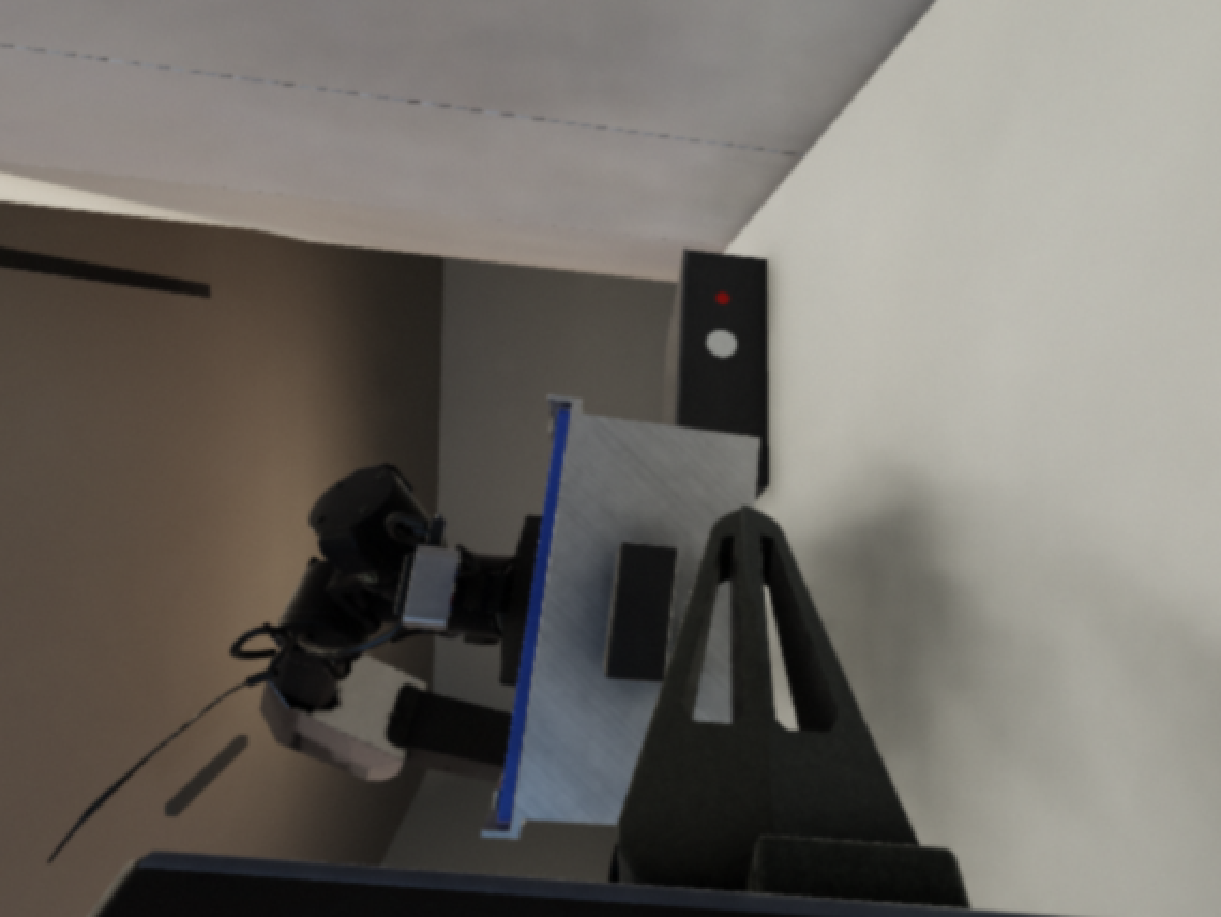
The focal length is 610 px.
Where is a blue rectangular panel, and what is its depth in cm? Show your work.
Location: (543, 540)
Edge pixels: (503, 822), (564, 407)
Size in the image = √((564 − 503)² + (822 − 407)²) = 419 px
Physical size ≈ 12.4 cm
Distance from the camera = focal length × physical size / size in the image = 610 × 12.4 / 419 = 18.1 cm
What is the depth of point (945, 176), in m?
0.234
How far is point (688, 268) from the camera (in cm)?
53.0
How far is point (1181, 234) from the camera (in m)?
0.130
